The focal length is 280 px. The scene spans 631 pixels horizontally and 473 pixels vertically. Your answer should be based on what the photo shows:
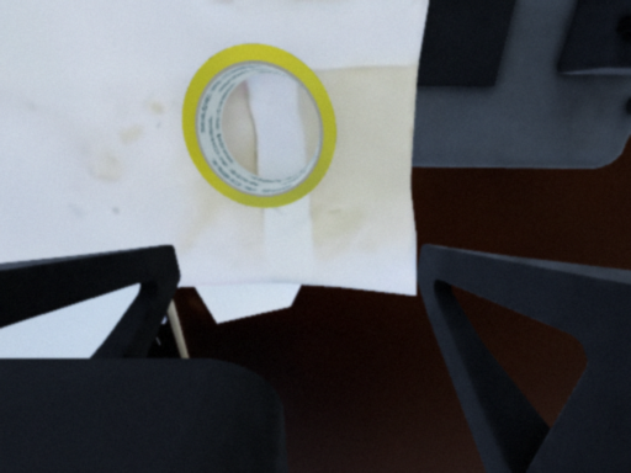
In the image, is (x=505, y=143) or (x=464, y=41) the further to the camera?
(x=505, y=143)

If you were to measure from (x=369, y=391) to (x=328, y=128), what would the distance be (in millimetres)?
1151

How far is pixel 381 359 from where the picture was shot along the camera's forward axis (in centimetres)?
100.7

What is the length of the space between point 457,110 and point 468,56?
0.255 feet

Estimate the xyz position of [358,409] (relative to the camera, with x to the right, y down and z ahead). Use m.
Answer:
(0.175, 0.711, 1.129)

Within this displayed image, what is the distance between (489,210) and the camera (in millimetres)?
763

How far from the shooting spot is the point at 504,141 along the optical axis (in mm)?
492

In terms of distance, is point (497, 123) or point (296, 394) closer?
point (497, 123)

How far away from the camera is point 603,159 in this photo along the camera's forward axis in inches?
20.06

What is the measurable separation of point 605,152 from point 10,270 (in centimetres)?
75.4

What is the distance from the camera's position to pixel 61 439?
0.016m

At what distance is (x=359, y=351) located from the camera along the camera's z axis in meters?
0.992

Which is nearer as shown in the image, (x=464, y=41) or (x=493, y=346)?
(x=464, y=41)

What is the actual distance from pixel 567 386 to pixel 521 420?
4.813 feet

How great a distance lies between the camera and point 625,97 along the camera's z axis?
46.3cm

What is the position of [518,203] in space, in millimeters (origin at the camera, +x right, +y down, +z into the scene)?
(557, -90, 756)

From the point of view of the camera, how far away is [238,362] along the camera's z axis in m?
1.017
